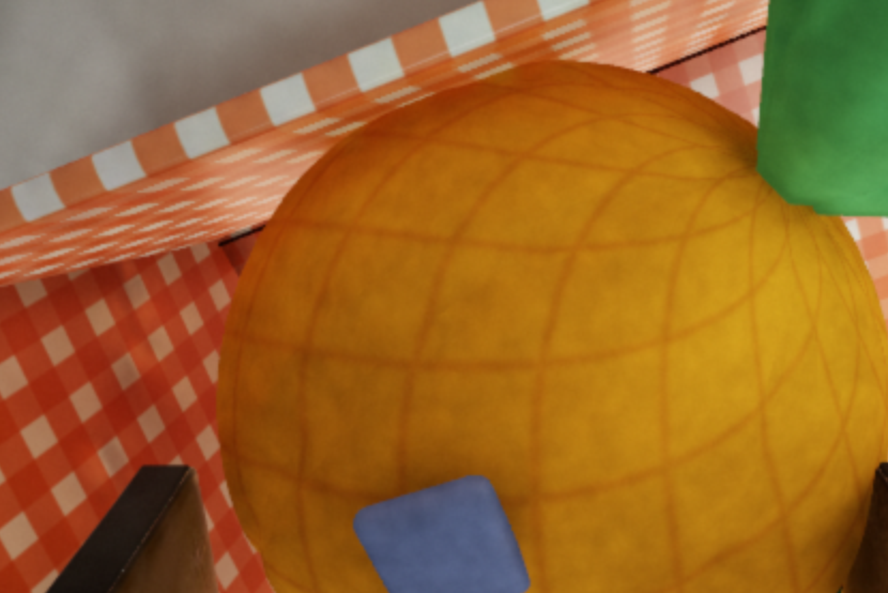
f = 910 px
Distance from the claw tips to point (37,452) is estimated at 8.3 centimeters.
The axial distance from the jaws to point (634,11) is 0.6 centimeters.
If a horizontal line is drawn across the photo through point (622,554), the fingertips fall above it.
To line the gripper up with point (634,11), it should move 1.2 centimeters to the right and 6.3 centimeters up.
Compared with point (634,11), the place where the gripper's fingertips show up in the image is lower.
